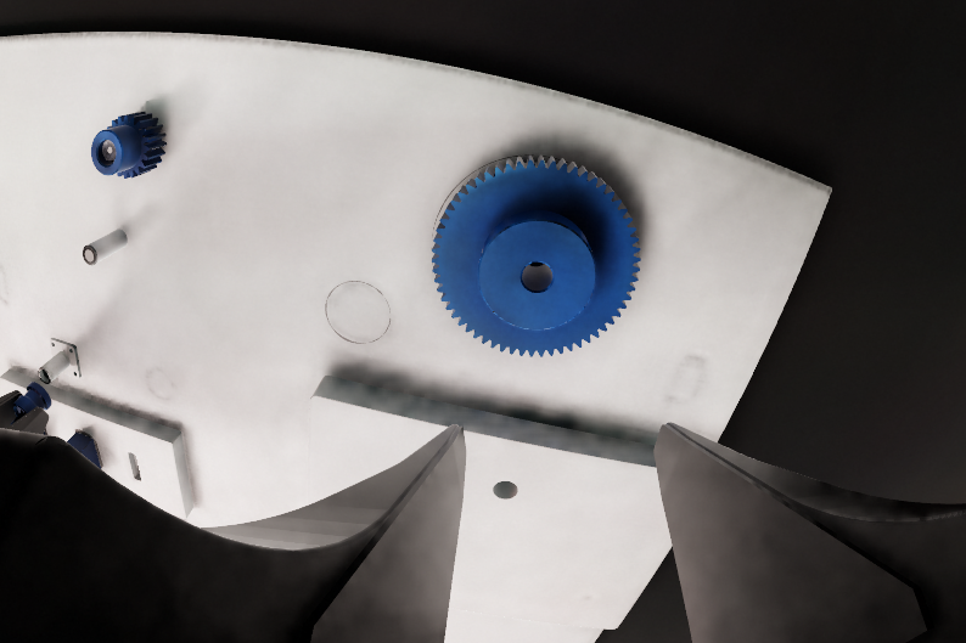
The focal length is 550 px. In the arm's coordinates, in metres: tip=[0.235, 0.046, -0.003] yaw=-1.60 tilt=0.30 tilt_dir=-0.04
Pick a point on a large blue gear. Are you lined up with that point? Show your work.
Large blue gear: pixel (571, 302)
Where the gripper would land: (552, 343)
Offset right in the image ≈ 0.004 m
Offset up in the image ≈ 0.019 m
Image right, in the arm's axes = (cos(yaw), sin(yaw)) = (cos(-1.60), sin(-1.60)) = (-0.029, -1.000)
Image up, in the arm's axes = (-sin(yaw), cos(yaw)) = (1.000, -0.029)
Move = offset right × image right + offset up × image up = 0.004 × (-0.029, -1.000) + 0.019 × (1.000, -0.029) = (0.019, -0.005) m
Target = tip + move = (0.235, 0.046) + (0.019, -0.005) = (0.254, 0.041) m
Length of the move = √(0.019² + (-0.005)²) = 0.01965 m
Lined up (within 0.02 m)? 0.01965 < 0.02, so yes
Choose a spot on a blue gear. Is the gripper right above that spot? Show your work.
Blue gear: pixel (130, 158)
Where the gripper would land: (552, 343)
Offset right in the image ≈ -0.133 m
Offset up in the image ≈ 0.069 m
Image right, in the arm's axes = (cos(yaw), sin(yaw)) = (cos(-1.60), sin(-1.60)) = (-0.029, -1.000)
Image up, in the arm's axes = (-sin(yaw), cos(yaw)) = (1.000, -0.029)
Move = offset right × image right + offset up × image up = -0.133 × (-0.029, -1.000) + 0.069 × (1.000, -0.029) = (0.073, 0.131) m
Target = tip + move = (0.235, 0.046) + (0.073, 0.131) = (0.308, 0.177) m
Length of the move = √(0.073² + 0.131²) = 0.150 m
Lined up (within 0.02 m)? 0.150 ≥ 0.02, so no
